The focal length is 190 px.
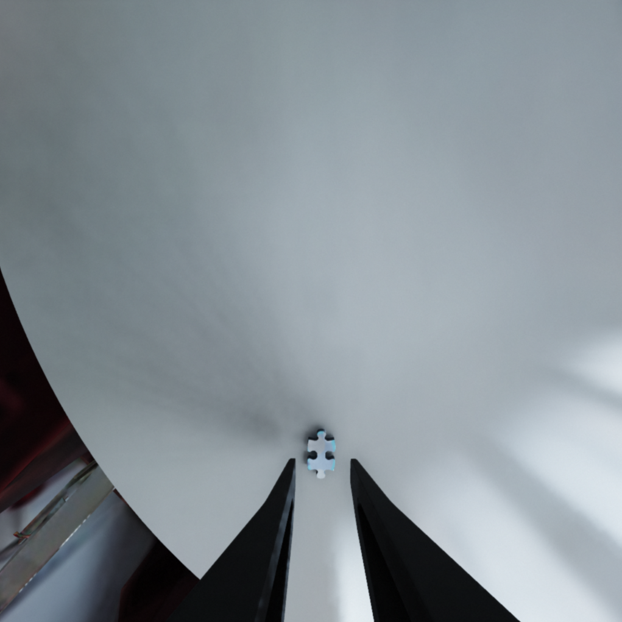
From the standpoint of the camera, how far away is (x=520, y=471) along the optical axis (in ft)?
0.367

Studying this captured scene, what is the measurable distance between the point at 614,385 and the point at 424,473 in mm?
119

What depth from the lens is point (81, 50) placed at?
9.0 cm

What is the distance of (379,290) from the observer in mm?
101

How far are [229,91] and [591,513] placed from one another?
12.37 inches

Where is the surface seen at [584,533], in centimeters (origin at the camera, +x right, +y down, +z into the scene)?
(16.9, 13.7, 11.6)

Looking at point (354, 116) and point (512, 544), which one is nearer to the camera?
point (354, 116)

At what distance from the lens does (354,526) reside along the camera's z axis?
0.381ft

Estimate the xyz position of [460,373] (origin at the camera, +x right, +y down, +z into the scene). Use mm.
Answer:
(84, 35, 106)

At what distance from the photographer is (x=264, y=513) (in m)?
0.062

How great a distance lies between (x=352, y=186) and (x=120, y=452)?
0.200m

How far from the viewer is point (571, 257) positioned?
0.099 metres

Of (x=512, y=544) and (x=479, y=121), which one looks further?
(x=512, y=544)

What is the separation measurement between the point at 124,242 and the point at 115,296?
0.097ft

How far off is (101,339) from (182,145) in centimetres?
11.2

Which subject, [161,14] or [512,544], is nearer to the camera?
[161,14]

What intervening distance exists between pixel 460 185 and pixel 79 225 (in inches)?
7.84

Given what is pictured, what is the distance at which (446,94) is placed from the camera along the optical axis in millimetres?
92

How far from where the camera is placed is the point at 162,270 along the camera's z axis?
0.331ft

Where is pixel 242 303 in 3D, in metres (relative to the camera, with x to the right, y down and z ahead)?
(-0.037, -0.005, 0.103)

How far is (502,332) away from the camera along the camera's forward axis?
104 mm
